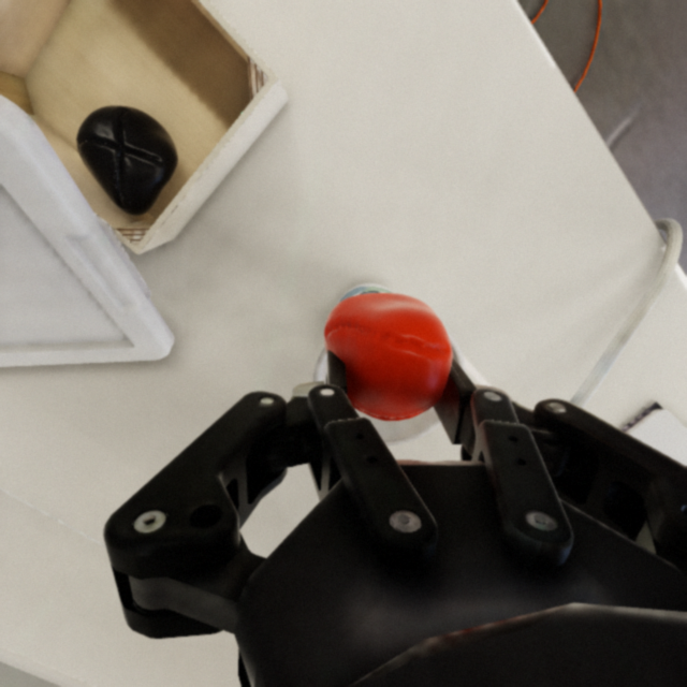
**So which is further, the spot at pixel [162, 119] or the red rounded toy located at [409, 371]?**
The spot at pixel [162, 119].

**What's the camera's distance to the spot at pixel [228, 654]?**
Approx. 444 mm.

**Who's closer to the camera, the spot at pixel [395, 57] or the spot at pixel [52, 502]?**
The spot at pixel [395, 57].

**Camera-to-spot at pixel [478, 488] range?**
Approx. 90 mm.

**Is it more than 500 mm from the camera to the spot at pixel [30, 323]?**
No.

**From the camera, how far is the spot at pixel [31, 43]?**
Approx. 241 mm.

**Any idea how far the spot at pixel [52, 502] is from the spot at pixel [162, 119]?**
Approx. 378 mm.

